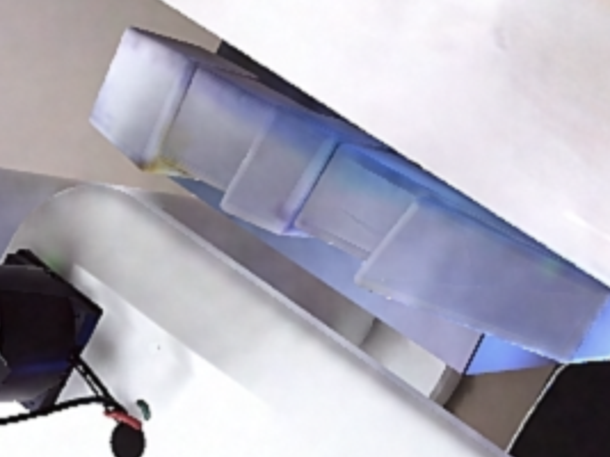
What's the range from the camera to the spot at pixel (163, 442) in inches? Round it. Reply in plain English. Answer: 27 inches.
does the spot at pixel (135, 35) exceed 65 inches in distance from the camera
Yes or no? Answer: no
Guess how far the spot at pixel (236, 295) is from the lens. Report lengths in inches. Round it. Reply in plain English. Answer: Roughly 27 inches from the viewpoint.
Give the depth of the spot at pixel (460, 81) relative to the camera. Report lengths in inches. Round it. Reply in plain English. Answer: That's 25 inches.
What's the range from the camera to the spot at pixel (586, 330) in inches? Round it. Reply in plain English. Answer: Roughly 34 inches.
